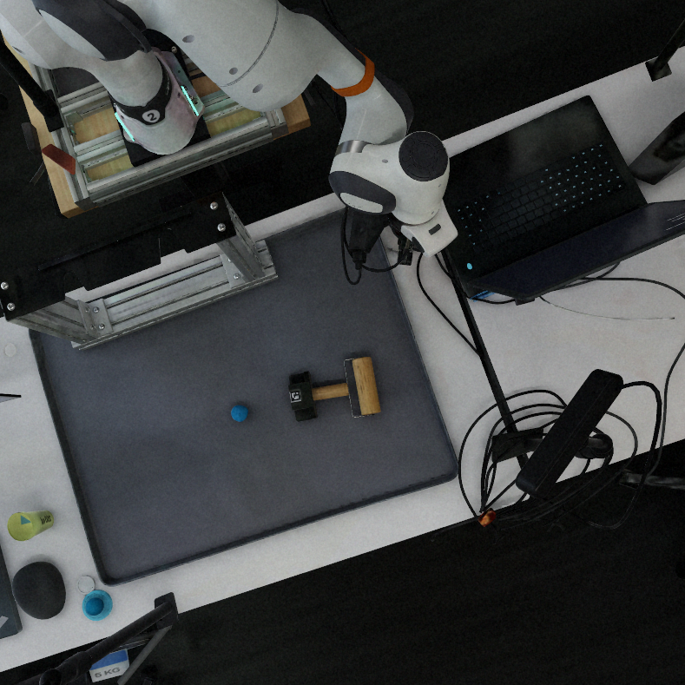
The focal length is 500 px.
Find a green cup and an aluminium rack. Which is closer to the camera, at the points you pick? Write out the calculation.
Green cup: at (28, 529), depth ~ 103.7 cm
Aluminium rack: at (36, 298), depth ~ 85.0 cm
Compare the depths: 85.0 < 103.7
Closer to the camera: aluminium rack
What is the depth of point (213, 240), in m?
0.83
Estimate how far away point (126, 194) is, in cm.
113.1
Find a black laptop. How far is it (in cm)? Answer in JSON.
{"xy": [572, 214], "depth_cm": 101.0}
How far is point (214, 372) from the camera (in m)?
1.10
